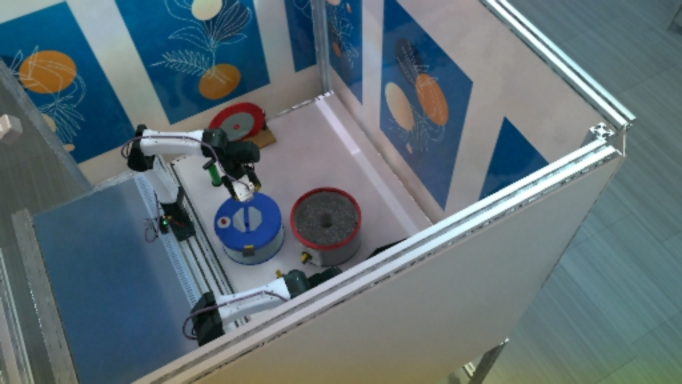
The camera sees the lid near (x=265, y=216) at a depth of 6.3 feet.
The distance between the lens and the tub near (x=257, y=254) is 6.3 feet.
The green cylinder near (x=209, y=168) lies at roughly 6.8 feet from the camera.
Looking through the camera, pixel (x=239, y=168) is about 5.8 feet away.
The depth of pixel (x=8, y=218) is 10.0 feet.
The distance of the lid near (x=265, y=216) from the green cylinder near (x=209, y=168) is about 1.0 feet.
